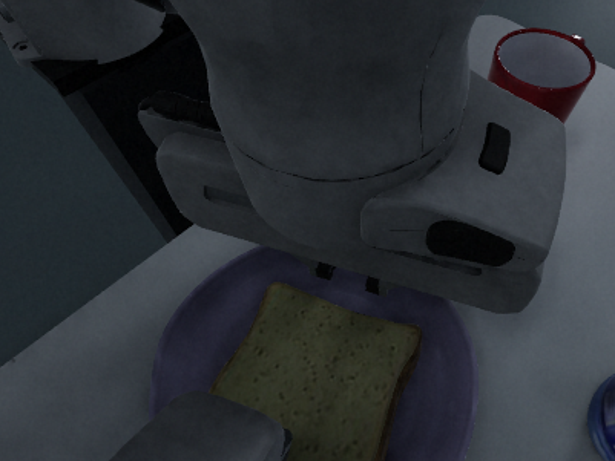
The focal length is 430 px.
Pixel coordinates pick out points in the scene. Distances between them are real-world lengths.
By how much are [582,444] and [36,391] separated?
0.357 metres

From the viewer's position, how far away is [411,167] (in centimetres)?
13.0

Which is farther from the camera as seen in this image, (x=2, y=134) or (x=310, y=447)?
(x=2, y=134)

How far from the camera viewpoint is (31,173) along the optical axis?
135.2 centimetres

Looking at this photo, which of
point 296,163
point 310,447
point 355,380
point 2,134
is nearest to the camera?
point 296,163

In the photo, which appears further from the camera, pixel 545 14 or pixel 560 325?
pixel 545 14

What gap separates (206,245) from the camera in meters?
0.353

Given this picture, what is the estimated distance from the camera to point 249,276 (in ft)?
1.019

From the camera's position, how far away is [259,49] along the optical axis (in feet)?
0.310

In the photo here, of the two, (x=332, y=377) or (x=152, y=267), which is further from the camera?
(x=152, y=267)

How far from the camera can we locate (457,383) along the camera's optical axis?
252 millimetres

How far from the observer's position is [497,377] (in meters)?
0.271

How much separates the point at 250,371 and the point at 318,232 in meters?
0.140

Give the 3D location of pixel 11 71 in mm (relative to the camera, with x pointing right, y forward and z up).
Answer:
(-1005, 1632, 542)

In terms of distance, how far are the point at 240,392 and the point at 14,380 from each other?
0.165 meters

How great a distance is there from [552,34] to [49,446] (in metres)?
0.453

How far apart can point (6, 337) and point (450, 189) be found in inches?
47.87

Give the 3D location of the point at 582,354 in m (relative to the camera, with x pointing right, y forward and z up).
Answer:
(0.192, 0.272, -0.087)

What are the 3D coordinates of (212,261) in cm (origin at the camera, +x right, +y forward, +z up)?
(-7.3, 34.4, -2.5)

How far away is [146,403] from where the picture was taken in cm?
28.8

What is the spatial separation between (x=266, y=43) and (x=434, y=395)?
0.238 meters

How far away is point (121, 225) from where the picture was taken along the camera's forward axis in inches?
47.92

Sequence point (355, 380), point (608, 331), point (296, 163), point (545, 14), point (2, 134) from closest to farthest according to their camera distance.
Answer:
point (296, 163) → point (355, 380) → point (608, 331) → point (2, 134) → point (545, 14)
